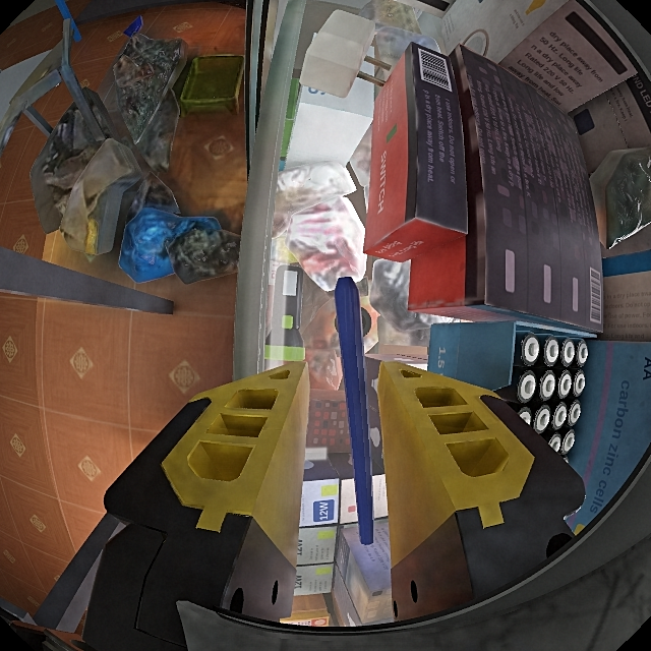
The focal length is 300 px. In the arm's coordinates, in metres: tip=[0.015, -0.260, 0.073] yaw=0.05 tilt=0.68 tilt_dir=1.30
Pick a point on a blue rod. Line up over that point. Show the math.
Blue rod: pixel (354, 412)
Where the gripper would land: (323, 363)
Offset right in the image ≈ 0.012 m
Offset up in the image ≈ -0.020 m
Image right, in the arm's axes = (cos(yaw), sin(yaw)) = (cos(0.05), sin(0.05)) = (0.999, 0.050)
Image up, in the arm's axes = (-sin(yaw), cos(yaw)) = (-0.050, 0.999)
Move = offset right × image right + offset up × image up = 0.012 × (0.999, 0.050) + (-0.020) × (-0.050, 0.999) = (0.013, -0.019) m
Goal = tip + move = (0.015, -0.260) + (0.013, -0.019) = (0.028, -0.279) m
Length of the move = √(0.013² + (-0.019)²) = 0.023 m
Already lined up (within 0.02 m)? 0.023 ≥ 0.02, so no
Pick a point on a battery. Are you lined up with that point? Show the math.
Battery: pixel (567, 355)
Where the gripper would land: (323, 363)
Offset right in the image ≈ 0.095 m
Offset up in the image ≈ 0.003 m
Image right, in the arm's axes = (cos(yaw), sin(yaw)) = (cos(0.05), sin(0.05)) = (0.999, 0.050)
Image up, in the arm's axes = (-sin(yaw), cos(yaw)) = (-0.050, 0.999)
Move = offset right × image right + offset up × image up = 0.095 × (0.999, 0.050) + 0.003 × (-0.050, 0.999) = (0.095, 0.008) m
Goal = tip + move = (0.015, -0.260) + (0.095, 0.008) = (0.110, -0.252) m
Length of the move = √(0.095² + 0.008²) = 0.095 m
Lined up (within 0.02 m)? 0.095 ≥ 0.02, so no
